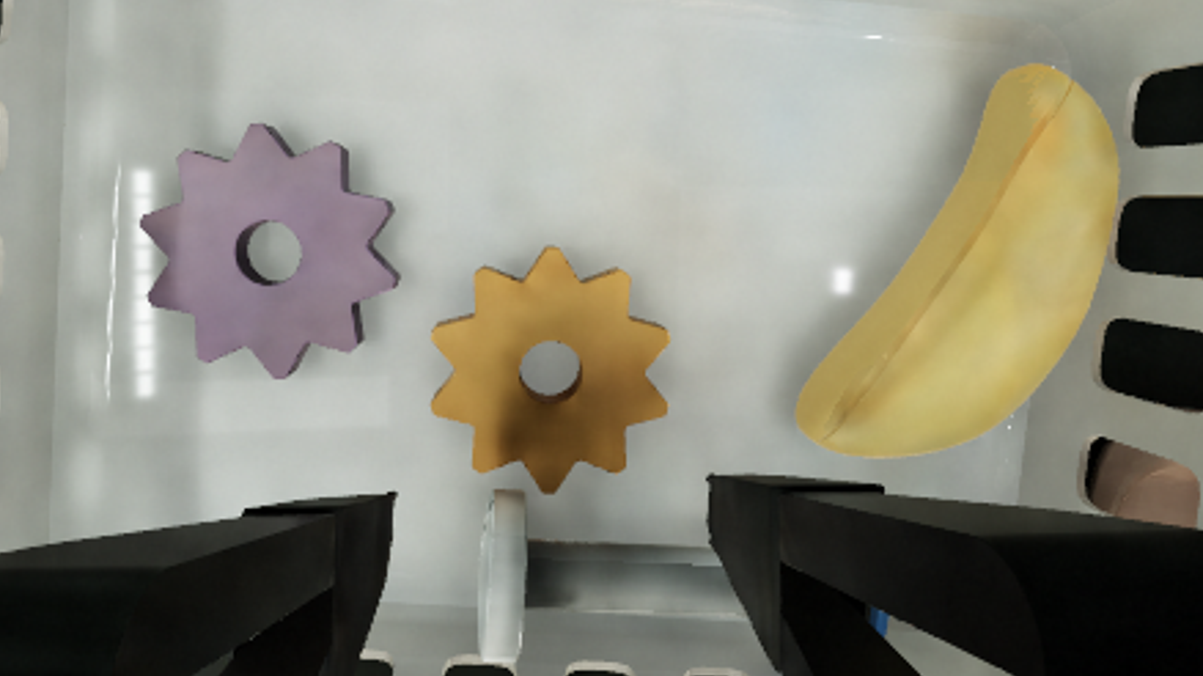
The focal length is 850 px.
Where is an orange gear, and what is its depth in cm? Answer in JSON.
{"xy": [465, 344], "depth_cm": 18.2}
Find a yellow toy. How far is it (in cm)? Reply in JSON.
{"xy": [959, 375], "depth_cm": 16.9}
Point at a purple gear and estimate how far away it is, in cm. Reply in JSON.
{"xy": [188, 237], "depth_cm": 17.7}
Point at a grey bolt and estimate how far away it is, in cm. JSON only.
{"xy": [693, 581], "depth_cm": 17.5}
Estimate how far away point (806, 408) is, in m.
0.183
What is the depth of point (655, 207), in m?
0.191
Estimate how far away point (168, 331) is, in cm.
18.7
